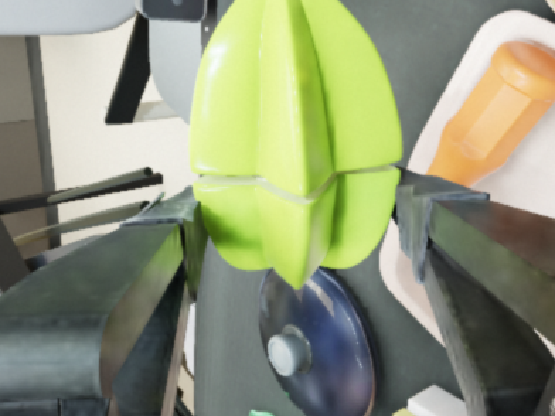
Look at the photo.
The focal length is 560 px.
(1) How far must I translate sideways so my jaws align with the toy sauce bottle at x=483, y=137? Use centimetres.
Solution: 7.5 cm to the right
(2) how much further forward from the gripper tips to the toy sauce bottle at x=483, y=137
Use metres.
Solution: ~0.062 m
